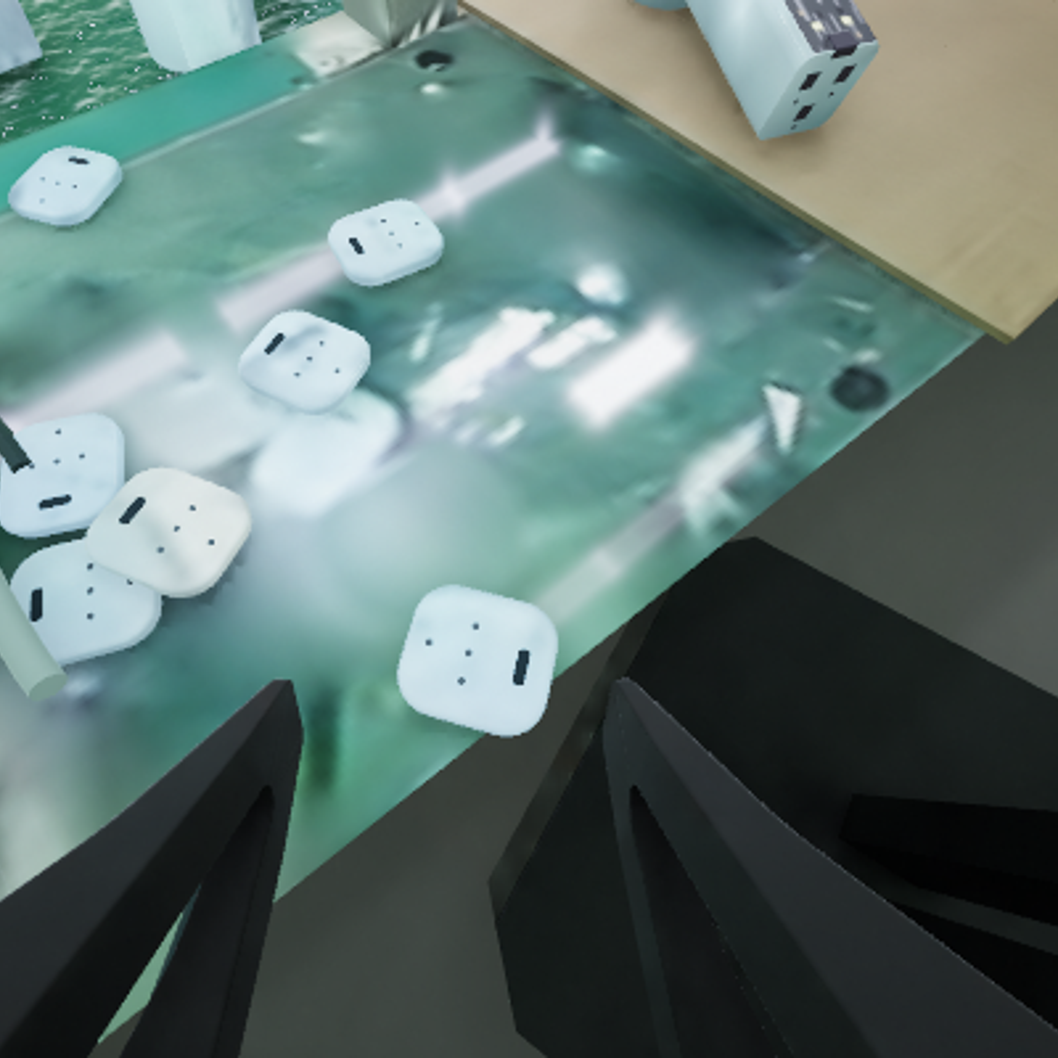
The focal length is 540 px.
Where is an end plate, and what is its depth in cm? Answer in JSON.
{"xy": [511, 651], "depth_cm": 13.2}
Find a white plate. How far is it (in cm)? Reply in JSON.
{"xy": [70, 175], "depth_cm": 20.1}
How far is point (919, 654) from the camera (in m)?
0.648
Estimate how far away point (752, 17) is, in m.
0.194
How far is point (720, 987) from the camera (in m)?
0.065
